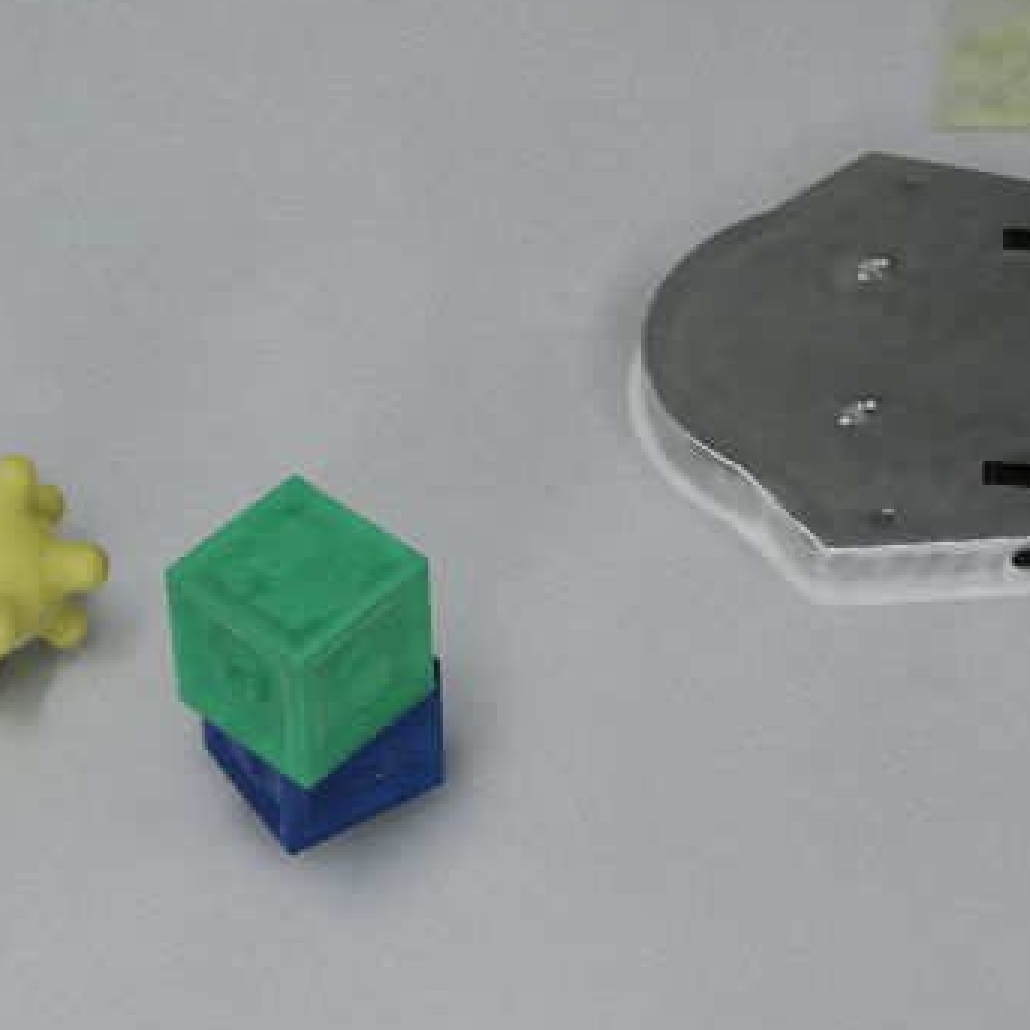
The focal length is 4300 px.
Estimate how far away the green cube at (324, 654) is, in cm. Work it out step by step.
Real size ~ 7.5 cm
Opposite edges: (221, 527), (384, 728)
Apparent size = sqrt((384 - 221)**2 + (728 - 527)**2) = 259 px
Depth = focal length * real size / apparent size = 4300 * 7.5 / 259 = 124.5 cm
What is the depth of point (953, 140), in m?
1.489
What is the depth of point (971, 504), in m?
1.328
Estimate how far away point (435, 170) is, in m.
1.493
